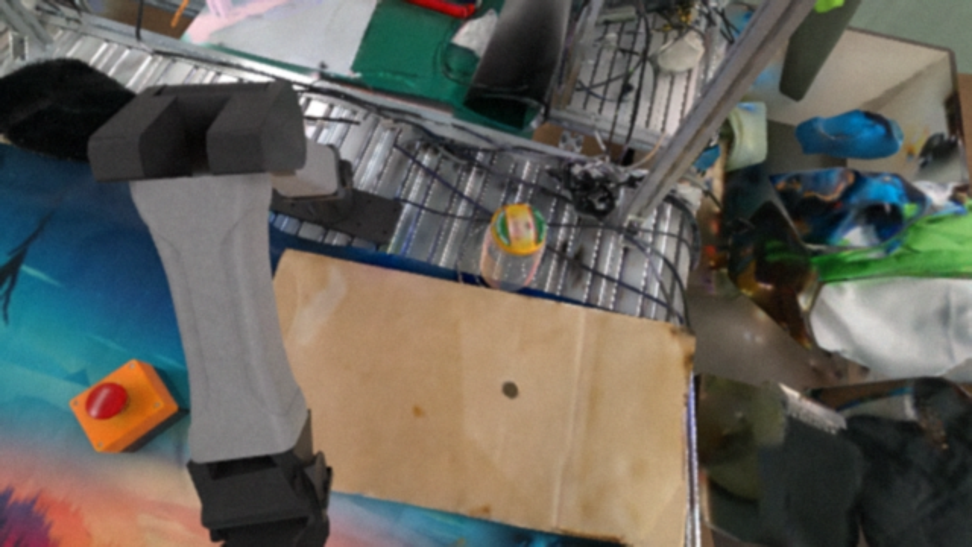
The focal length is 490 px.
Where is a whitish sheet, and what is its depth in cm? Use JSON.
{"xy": [322, 23], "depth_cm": 91.6}
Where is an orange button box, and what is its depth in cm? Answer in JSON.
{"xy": [134, 409], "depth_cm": 55.1}
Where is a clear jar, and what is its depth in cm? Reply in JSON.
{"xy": [508, 271], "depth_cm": 63.4}
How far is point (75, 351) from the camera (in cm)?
63.1
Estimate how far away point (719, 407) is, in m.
0.80
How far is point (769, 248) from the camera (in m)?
1.08
